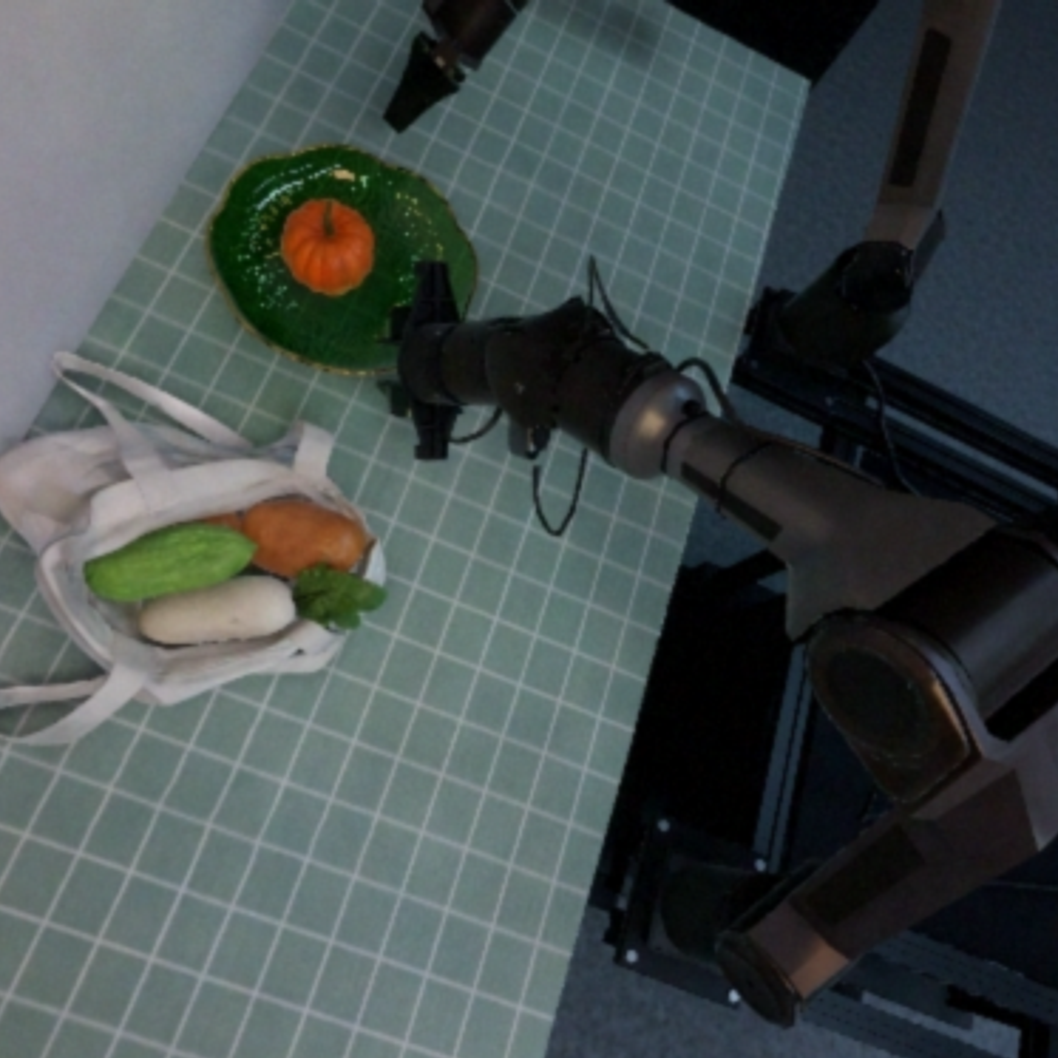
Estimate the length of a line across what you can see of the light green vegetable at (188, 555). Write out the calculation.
Physical span: about 12.1 cm
Edges: (85, 576), (255, 542)
Span in pixels = sqrt((255 - 85)^2 + (576 - 542)^2) = 173 px
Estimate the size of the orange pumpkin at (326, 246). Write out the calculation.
Physical span: about 8.3 cm
Edges: (281, 246), (373, 246)
Span in pixels = 373 - 281 = 92 px
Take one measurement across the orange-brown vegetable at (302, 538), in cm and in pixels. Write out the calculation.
Physical span: about 8.7 cm
Edges: (249, 538), (365, 538)
Span in pixels = 365 - 249 = 116 px
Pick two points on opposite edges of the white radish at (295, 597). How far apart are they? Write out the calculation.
Physical span: about 18.4 cm
Edges: (139, 612), (385, 590)
Span in pixels = sqrt((385 - 139)^2 + (612 - 590)^2) = 247 px
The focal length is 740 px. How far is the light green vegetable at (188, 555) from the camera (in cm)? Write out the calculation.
Distance = focal length * physical span / span in pixels = 740 * 12.1 / 173 = 51.8 cm
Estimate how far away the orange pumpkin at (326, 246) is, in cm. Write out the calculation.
Distance = focal length * physical span / span in pixels = 740 * 8.3 / 92 = 66.8 cm
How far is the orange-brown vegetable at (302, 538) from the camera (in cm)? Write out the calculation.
Distance = focal length * physical span / span in pixels = 740 * 8.7 / 116 = 55.5 cm
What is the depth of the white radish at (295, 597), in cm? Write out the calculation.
Distance = focal length * physical span / span in pixels = 740 * 18.4 / 247 = 55.1 cm
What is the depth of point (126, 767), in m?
0.560
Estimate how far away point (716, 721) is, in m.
1.144
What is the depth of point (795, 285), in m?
1.911
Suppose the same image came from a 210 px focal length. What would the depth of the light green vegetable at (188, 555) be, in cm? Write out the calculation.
Distance = focal length * physical span / span in pixels = 210 * 12.1 / 173 = 14.7 cm
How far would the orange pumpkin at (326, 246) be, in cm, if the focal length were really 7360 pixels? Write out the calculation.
Distance = focal length * physical span / span in pixels = 7360 * 8.3 / 92 = 664.0 cm
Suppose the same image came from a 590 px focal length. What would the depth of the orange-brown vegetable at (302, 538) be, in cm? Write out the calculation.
Distance = focal length * physical span / span in pixels = 590 * 8.7 / 116 = 44.2 cm
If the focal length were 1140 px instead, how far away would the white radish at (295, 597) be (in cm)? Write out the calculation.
Distance = focal length * physical span / span in pixels = 1140 * 18.4 / 247 = 84.9 cm
